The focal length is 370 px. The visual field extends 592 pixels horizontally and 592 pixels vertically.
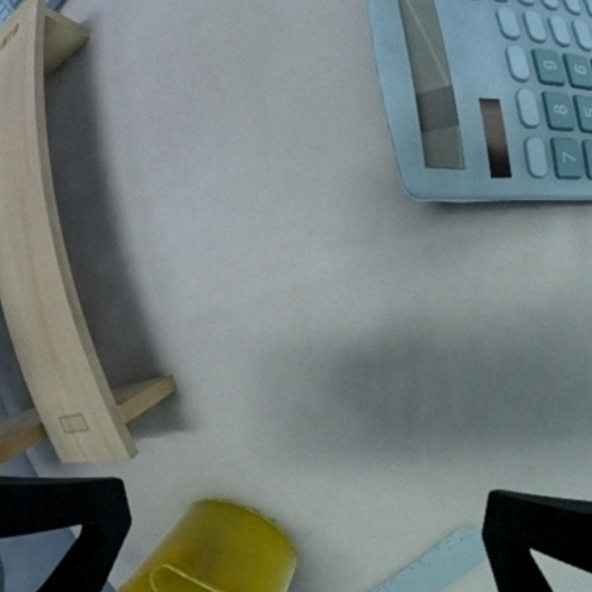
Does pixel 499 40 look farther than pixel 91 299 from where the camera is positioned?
No

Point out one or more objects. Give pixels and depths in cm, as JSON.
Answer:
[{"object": "light wooden tiered shelf", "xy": [80, 432], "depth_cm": 17.2}, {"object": "light blue calculator", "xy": [553, 84], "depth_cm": 11.6}]

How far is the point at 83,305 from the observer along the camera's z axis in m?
0.228

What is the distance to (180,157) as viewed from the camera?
191 millimetres

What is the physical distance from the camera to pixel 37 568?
24.1 centimetres

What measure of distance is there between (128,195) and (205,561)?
0.693 feet

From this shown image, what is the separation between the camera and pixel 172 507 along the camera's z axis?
0.774 ft

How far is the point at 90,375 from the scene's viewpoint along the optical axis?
161mm

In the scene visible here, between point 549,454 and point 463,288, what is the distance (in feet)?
0.357

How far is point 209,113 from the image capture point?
0.182 m

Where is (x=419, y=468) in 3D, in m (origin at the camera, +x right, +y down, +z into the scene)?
(0.065, 0.094, 0.180)

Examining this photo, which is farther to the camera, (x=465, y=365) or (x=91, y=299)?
(x=91, y=299)

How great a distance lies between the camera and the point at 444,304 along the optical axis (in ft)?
0.538

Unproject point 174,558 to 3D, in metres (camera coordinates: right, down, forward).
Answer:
(-0.071, 0.142, 0.163)

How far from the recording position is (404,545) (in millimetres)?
190

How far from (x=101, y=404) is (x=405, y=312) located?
15.4cm

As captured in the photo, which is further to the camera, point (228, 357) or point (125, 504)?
point (228, 357)

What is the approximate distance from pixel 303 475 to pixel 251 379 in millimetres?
65
